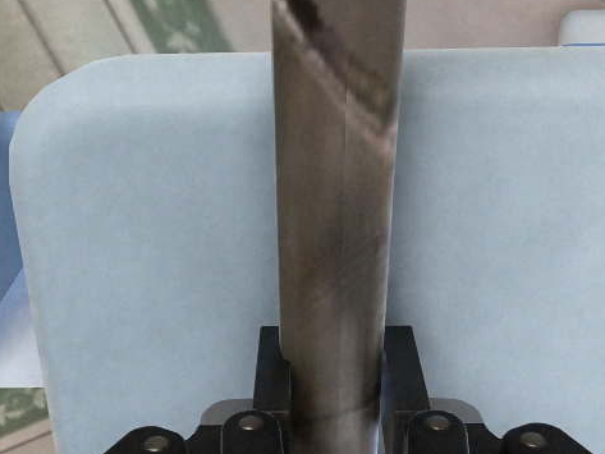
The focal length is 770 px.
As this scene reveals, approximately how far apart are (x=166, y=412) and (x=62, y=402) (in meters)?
0.03

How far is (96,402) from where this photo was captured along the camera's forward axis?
218mm

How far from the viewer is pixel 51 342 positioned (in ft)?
0.70

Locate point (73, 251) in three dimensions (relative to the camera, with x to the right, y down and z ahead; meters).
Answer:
(-0.060, 0.006, 0.202)

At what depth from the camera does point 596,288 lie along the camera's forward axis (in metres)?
0.20

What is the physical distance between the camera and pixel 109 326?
210 millimetres

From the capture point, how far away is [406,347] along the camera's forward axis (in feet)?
0.61

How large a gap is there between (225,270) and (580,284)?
0.305ft

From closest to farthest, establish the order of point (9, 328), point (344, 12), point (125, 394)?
point (344, 12) → point (125, 394) → point (9, 328)

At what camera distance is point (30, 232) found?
0.20 m

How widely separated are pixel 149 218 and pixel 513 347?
103 mm

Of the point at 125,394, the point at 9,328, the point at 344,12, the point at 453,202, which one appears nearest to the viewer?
the point at 344,12

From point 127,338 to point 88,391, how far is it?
0.070 ft

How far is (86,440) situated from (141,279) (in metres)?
0.06

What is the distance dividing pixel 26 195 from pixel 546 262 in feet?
0.44

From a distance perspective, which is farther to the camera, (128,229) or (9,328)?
(9,328)

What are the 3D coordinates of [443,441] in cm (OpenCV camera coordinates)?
(2.8, 4.2, 14.9)

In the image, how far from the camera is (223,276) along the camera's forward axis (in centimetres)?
20.3

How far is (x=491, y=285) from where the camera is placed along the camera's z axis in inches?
7.93

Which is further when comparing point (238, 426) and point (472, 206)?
point (472, 206)

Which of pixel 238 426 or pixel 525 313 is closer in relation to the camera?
pixel 238 426

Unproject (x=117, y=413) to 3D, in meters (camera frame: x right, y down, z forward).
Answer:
(-0.053, 0.053, 0.219)

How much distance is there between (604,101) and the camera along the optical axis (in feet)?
0.60
